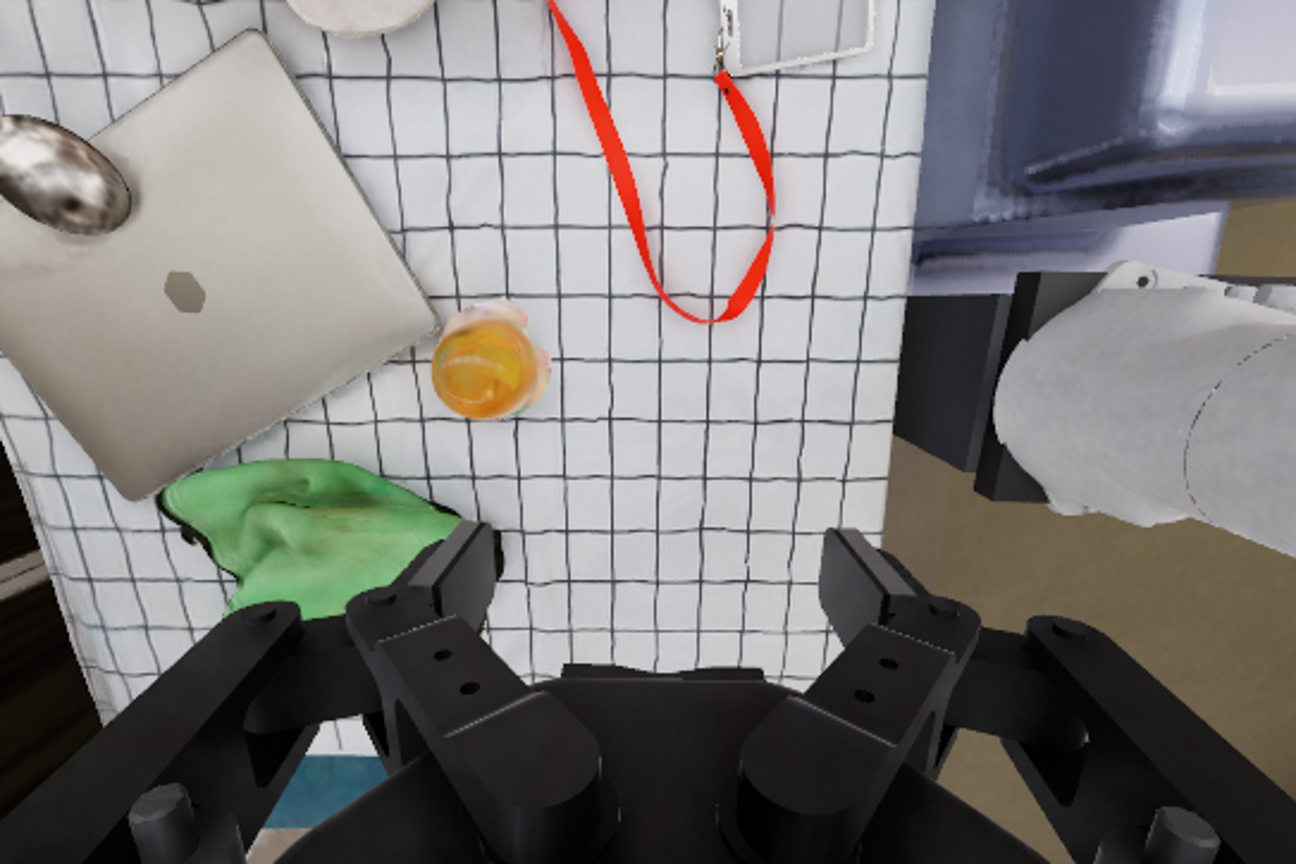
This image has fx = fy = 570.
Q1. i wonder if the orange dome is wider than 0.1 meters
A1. no

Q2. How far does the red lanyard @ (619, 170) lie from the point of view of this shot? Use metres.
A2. ~0.396 meters

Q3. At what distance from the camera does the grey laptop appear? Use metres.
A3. ~0.421 meters

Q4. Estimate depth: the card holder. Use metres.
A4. ~0.368 meters

